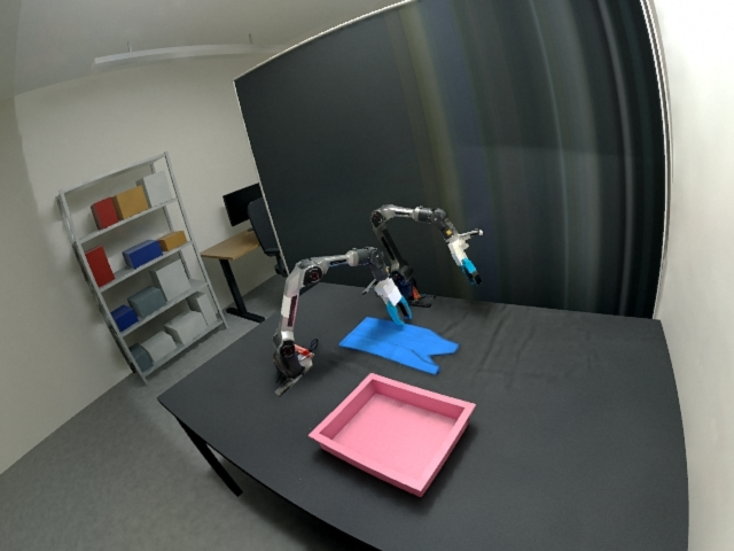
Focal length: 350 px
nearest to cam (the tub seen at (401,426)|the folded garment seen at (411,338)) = The tub.
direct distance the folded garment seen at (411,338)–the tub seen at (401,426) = 0.440 m.
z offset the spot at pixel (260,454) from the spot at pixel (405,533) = 0.290 m.
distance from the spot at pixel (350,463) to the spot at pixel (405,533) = 0.260 m.
